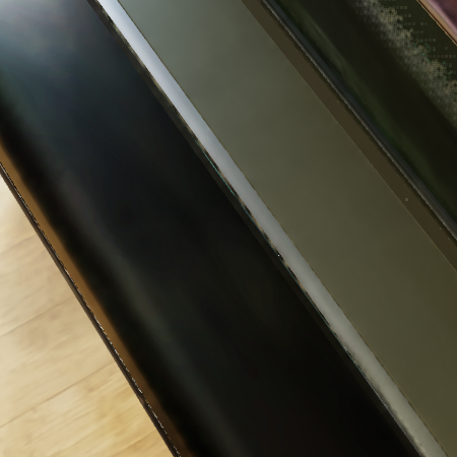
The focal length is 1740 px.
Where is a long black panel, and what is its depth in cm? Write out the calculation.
Position in the image: (37, 83)
Opposite edges: (55, 250), (200, 147)
Size in the image = √((200 − 55)² + (250 − 147)²) = 178 px
Physical size ≈ 19.3 cm
Distance = focal length × physical size ÷ size in the image = 1740 × 19.3 ÷ 178 = 188.7 cm
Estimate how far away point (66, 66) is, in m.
1.996
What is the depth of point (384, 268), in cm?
182.3
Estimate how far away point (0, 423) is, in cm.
263.4
